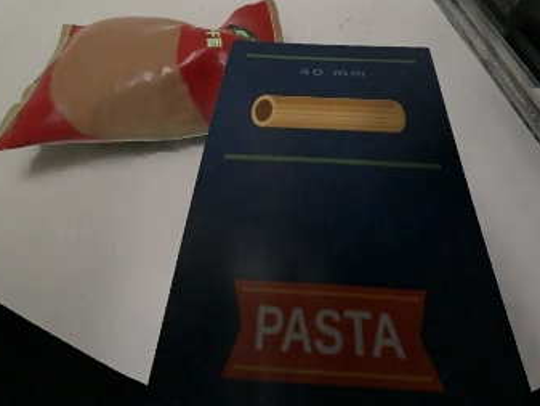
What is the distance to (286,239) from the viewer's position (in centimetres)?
6.8

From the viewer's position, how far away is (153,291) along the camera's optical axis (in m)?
0.214

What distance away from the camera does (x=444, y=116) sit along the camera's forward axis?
8.1 cm

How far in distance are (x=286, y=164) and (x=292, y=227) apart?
0.059ft

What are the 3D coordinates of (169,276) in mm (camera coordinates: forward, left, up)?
(217, 62, -47)

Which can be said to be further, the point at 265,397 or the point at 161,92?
the point at 161,92

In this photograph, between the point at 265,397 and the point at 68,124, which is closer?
the point at 265,397

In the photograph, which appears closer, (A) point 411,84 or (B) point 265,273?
(B) point 265,273

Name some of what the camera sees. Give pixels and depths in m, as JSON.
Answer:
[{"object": "red food bag", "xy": [85, 82], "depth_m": 0.236}]

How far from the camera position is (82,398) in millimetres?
55

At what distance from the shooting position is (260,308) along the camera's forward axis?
0.204 feet

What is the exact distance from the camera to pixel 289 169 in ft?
0.253

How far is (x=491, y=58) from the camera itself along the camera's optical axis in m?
0.317

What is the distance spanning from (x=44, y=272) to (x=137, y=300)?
0.227ft

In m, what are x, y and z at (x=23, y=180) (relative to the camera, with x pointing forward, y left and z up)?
(0.270, 0.189, 0.021)

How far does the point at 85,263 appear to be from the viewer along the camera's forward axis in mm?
229

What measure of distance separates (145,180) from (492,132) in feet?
1.023

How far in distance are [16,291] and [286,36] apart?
1.100 feet
